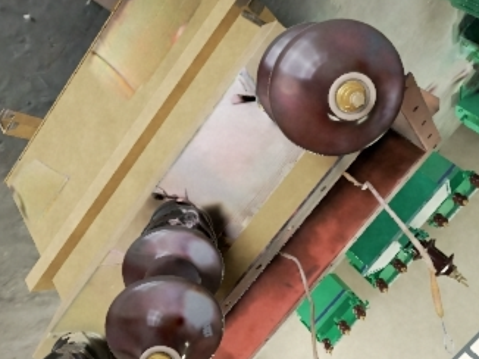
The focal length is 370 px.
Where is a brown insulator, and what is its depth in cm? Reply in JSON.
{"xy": [182, 262], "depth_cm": 49.0}
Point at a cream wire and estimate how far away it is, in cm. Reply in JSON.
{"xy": [416, 243], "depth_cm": 36.7}
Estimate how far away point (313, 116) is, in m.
0.36
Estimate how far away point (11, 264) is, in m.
1.38
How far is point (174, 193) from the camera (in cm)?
63.7
